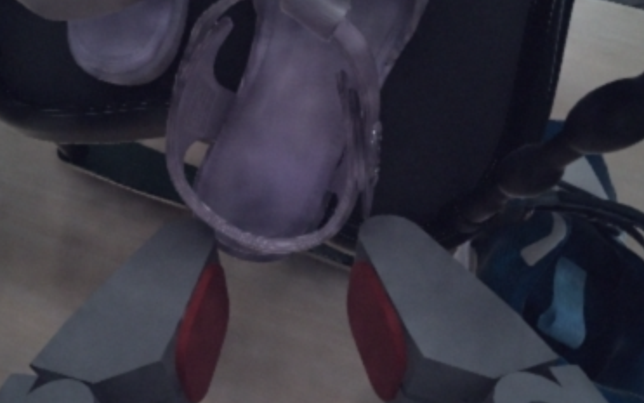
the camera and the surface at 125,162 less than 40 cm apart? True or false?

true

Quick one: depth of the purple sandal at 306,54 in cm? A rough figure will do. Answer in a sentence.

In this image, the depth of the purple sandal at 306,54 is roughly 13 cm.

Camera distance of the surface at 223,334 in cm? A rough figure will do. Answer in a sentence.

The surface at 223,334 is at a depth of 10 cm.

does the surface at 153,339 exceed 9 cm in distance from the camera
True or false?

false

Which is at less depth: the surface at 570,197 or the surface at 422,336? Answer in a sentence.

Comparing how far the surface at 570,197 and the surface at 422,336 are from the camera, the nearer is the surface at 422,336.

